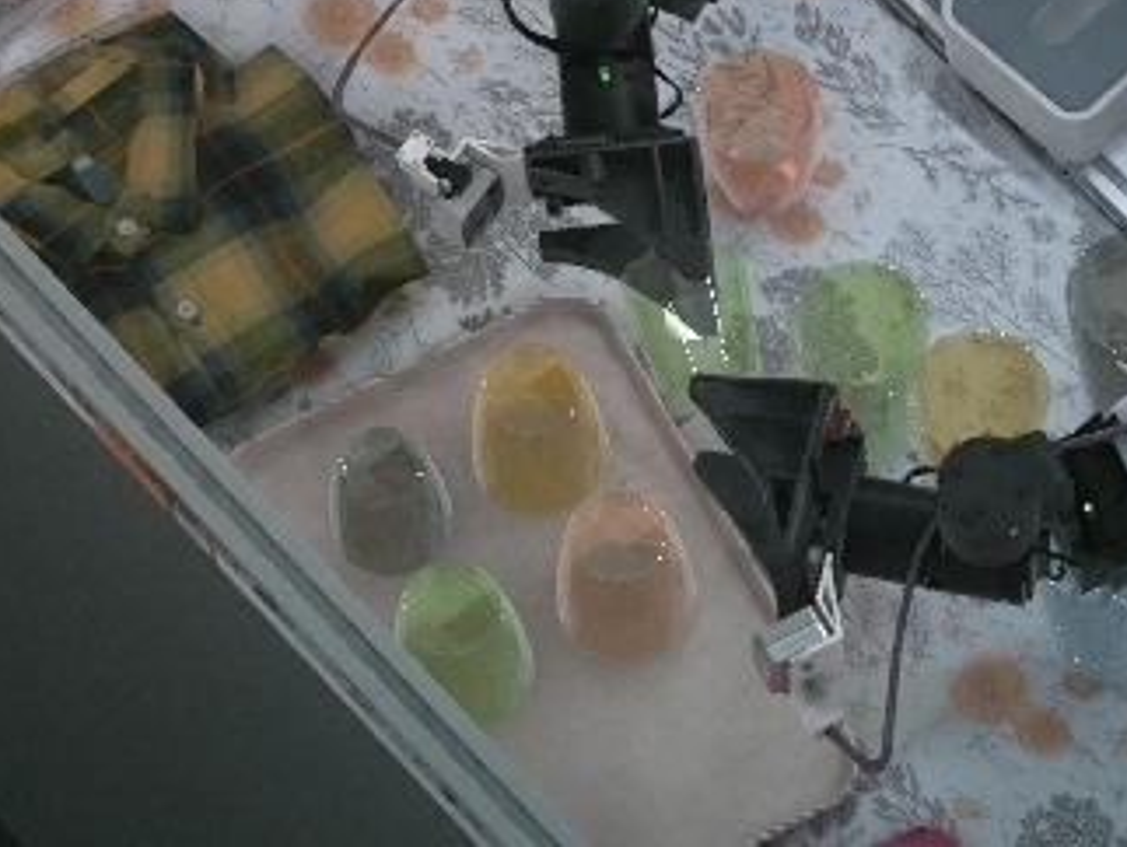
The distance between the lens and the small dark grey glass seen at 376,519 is 4.7 meters.
